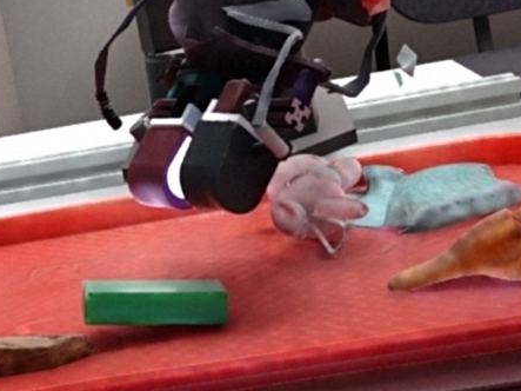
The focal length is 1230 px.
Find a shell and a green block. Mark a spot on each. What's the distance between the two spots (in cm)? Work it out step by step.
Shell: pixel (492, 243), depth ≈ 51.3 cm
Green block: pixel (98, 303), depth ≈ 52.5 cm
Gap across the image ≈ 16.7 cm
Depth gap = 52.5 − 51.3 = 1.2 cm
Total distance = √(gap across the image² + depth gap²) = √(16.7² + 1.2²) = 16.7 cm
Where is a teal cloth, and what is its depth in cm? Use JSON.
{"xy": [415, 205], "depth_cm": 61.6}
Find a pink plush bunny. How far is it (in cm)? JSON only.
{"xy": [308, 178], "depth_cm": 63.1}
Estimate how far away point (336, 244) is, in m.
0.619
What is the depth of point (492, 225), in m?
0.513
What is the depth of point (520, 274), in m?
0.516
